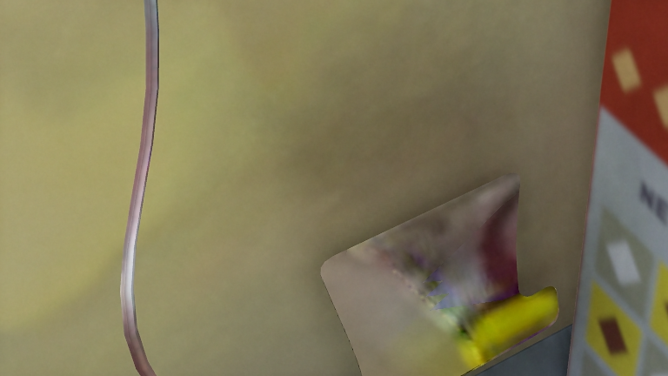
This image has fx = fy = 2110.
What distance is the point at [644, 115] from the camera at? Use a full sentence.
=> The camera is separated from the point at [644, 115] by 42.2cm.
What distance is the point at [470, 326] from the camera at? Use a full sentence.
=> The camera is separated from the point at [470, 326] by 42.8cm.
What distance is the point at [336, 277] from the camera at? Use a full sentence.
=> The camera is separated from the point at [336, 277] by 42.4cm.
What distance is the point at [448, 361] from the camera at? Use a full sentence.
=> The camera is separated from the point at [448, 361] by 41.9cm.
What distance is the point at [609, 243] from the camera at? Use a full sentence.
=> The camera is separated from the point at [609, 243] by 45.2cm.
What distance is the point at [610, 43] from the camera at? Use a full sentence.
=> The camera is separated from the point at [610, 43] by 42.3cm.
